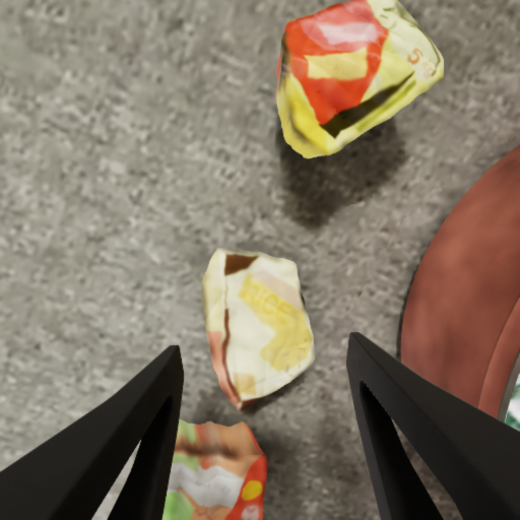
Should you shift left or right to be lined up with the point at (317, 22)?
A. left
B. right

B.

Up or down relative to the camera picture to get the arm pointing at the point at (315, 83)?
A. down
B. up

B.

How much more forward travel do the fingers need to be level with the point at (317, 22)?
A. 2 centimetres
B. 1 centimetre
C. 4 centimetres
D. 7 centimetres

D.

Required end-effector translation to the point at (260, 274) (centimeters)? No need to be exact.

left 0 centimetres, up 0 centimetres, forward 4 centimetres

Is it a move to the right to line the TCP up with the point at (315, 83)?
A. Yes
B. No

A.

